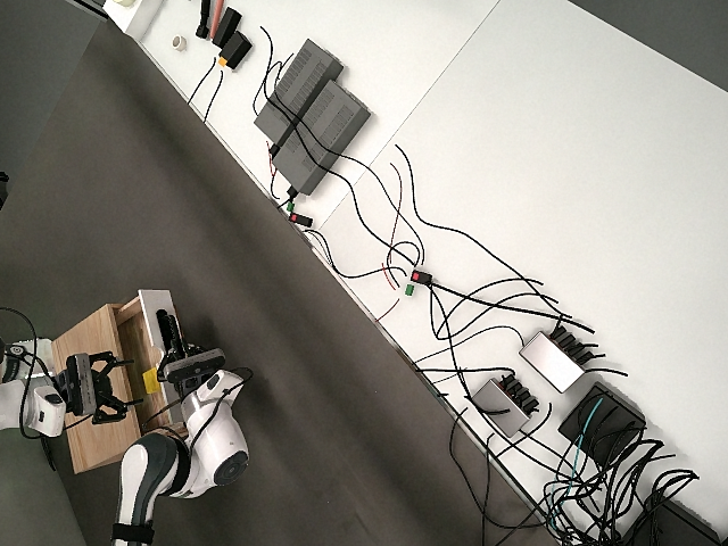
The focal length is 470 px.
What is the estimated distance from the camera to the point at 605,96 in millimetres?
833

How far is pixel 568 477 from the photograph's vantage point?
81.7 cm

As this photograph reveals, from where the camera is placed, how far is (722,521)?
0.715 metres

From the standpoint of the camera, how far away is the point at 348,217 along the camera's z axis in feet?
3.531

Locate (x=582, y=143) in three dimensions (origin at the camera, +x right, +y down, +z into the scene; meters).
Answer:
(0.394, -0.232, 0.846)

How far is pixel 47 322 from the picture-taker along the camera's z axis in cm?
164.3

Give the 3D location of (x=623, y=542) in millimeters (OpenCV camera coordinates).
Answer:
(415, 429, 751)

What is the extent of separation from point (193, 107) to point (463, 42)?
791 mm

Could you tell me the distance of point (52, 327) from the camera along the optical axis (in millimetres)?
1624

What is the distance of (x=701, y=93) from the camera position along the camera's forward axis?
0.764 m

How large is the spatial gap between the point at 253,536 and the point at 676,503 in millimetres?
903

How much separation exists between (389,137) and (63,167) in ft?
4.201

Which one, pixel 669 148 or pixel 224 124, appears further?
pixel 224 124

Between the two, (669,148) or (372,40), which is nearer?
(669,148)

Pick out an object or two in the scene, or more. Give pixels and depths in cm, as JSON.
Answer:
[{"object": "grey metal box", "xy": [325, 120], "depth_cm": 106.4}, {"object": "hub", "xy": [489, 402], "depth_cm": 87.1}, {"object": "adapter", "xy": [230, 55], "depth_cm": 124.9}, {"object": "black box", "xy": [623, 410], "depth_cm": 73.5}]

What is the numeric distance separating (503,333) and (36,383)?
0.878 meters

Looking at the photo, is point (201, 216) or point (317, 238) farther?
point (201, 216)

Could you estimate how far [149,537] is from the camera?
0.775 metres
